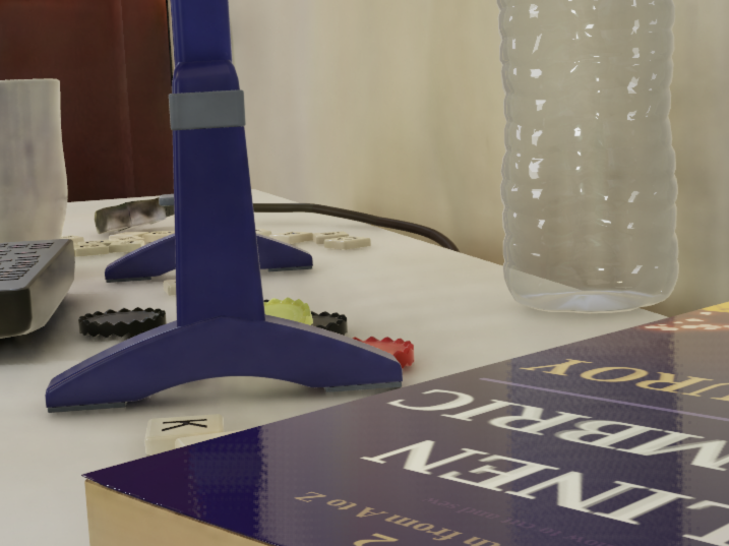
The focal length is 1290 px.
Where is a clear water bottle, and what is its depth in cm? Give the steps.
Pixel: (612, 64)
Edges: (505, 96), (670, 94)
Span in the image = √((670 − 505)² + (96 − 94)²) = 165 px
Actual span ≈ 5.8 cm
Distance = focal length × actual span ÷ span in the image = 1290 × 5.8 ÷ 165 = 45.3 cm
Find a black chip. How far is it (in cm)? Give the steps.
Pixel: (120, 326)
Edges: (79, 326), (165, 319)
Span in the image = √((165 − 79)² + (326 − 319)²) = 86 px
Actual span ≈ 3.2 cm
Distance = focal length × actual span ÷ span in the image = 1290 × 3.2 ÷ 86 = 48.0 cm
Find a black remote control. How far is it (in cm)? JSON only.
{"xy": [35, 283], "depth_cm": 44.6}
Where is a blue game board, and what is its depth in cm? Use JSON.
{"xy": [219, 313], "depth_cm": 35.9}
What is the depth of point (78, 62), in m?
2.08
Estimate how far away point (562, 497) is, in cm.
17.2
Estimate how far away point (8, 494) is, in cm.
28.6
